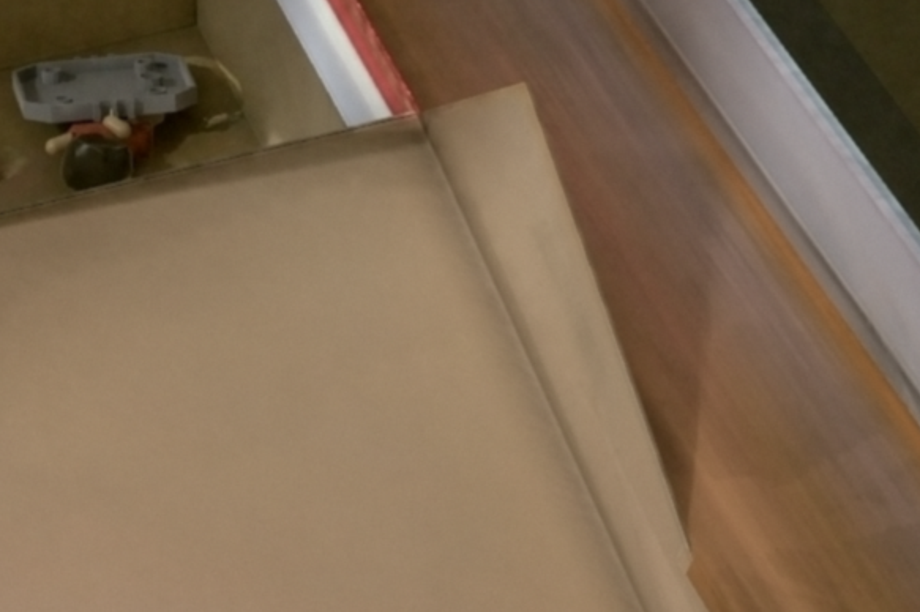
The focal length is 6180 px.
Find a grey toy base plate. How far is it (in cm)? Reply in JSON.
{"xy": [33, 82], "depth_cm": 200.9}
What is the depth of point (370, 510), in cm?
172.2
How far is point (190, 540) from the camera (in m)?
1.710
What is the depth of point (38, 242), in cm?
176.4
